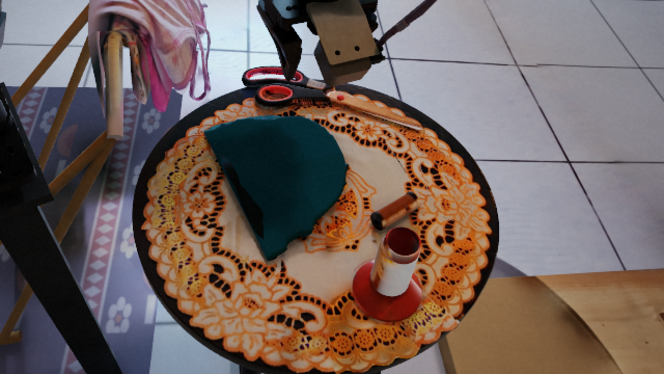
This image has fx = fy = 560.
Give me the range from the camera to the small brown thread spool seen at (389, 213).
25 inches.

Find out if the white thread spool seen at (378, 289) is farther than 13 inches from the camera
Yep.

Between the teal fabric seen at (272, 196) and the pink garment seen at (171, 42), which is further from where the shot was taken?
The pink garment.

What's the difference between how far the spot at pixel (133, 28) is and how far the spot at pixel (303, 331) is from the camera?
10 inches.

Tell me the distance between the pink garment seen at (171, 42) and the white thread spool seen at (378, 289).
21 inches.

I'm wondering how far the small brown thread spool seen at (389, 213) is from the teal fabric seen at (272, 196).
5 inches.

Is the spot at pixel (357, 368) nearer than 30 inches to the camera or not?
Yep.

